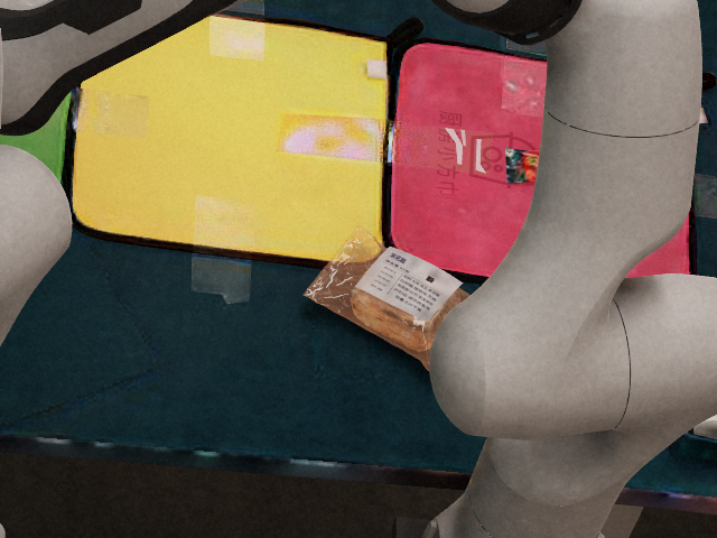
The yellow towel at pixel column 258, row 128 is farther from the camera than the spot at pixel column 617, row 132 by 0.66 m.
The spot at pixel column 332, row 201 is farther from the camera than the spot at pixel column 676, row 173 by 0.60 m.
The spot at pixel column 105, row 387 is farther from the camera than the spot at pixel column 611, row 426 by 0.34 m.
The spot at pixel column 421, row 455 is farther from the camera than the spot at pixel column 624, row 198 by 0.45 m.
